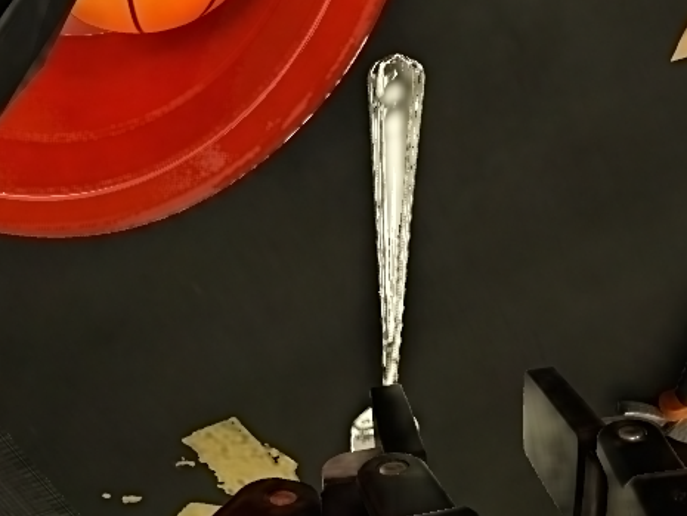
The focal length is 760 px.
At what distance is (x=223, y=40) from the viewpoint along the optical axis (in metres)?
0.18

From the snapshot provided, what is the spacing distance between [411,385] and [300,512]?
0.523 ft

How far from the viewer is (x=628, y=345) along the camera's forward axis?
267 mm

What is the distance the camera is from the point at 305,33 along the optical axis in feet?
0.52

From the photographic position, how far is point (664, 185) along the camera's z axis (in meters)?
0.24

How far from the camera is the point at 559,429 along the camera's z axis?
0.14m

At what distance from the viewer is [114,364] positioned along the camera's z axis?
0.26 m

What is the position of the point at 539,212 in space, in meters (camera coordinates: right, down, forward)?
(0.064, -0.014, 0.240)

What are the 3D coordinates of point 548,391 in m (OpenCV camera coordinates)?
(0.043, 0.028, 0.153)

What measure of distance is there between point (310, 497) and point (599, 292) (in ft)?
0.56

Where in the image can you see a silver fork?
(396, 181)

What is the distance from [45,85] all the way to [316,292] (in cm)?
10.9

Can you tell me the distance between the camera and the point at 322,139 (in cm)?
22.5

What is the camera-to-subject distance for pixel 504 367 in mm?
267
